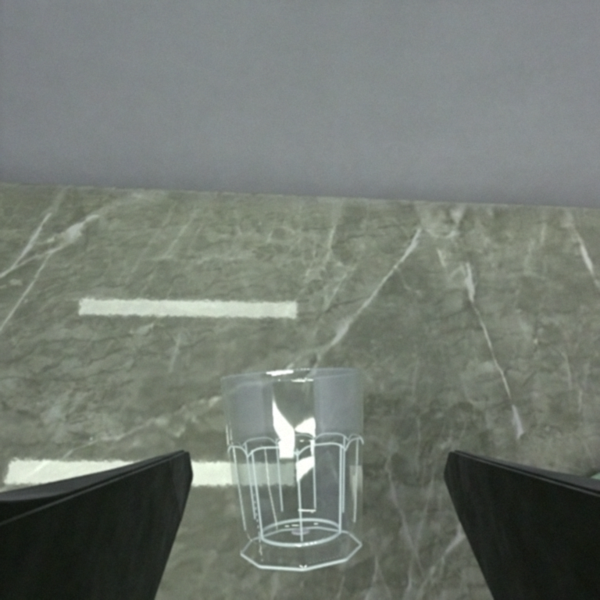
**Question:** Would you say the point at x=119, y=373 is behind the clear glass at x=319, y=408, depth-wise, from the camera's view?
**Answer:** yes

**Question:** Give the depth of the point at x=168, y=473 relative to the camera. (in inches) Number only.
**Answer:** 4.0

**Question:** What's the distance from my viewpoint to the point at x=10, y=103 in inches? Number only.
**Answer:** 10.2

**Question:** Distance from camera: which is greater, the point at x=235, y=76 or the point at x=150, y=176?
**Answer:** point at x=150, y=176

